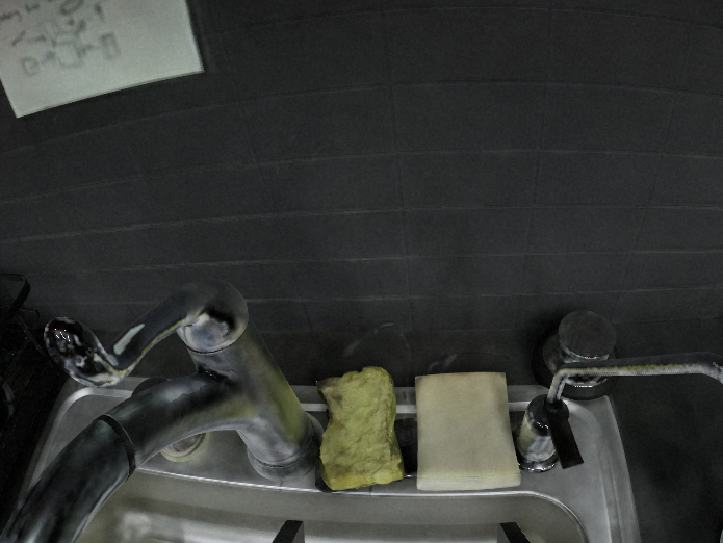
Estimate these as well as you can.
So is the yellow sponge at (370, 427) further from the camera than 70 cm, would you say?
no
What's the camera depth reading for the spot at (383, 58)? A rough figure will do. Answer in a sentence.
That's 27 cm.
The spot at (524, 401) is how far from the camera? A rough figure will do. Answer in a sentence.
The spot at (524, 401) sits about 37 cm away.
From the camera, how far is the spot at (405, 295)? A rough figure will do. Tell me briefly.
Looks like 41 cm.
